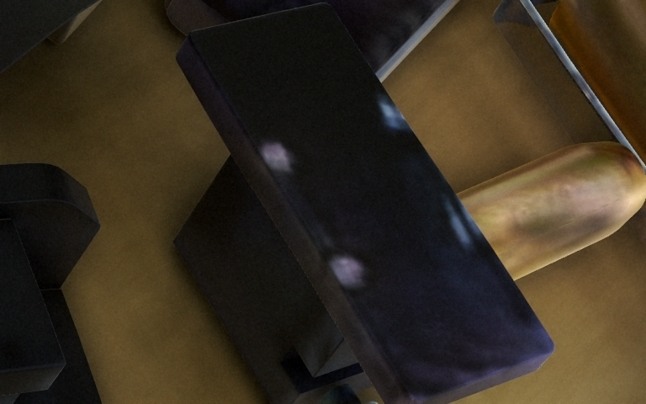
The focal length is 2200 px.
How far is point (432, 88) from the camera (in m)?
0.602
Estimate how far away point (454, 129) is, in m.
0.596
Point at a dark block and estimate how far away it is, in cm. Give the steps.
Position in the image: (328, 149)
Endpoints: (208, 301), (430, 157)
Apparent span = √((430 − 208)² + (301 − 157)²) = 265 px
Real span ≈ 6.2 cm
Distance = focal length × real span ÷ apparent span = 2200 × 6.2 ÷ 265 = 51.5 cm
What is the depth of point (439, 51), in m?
0.612
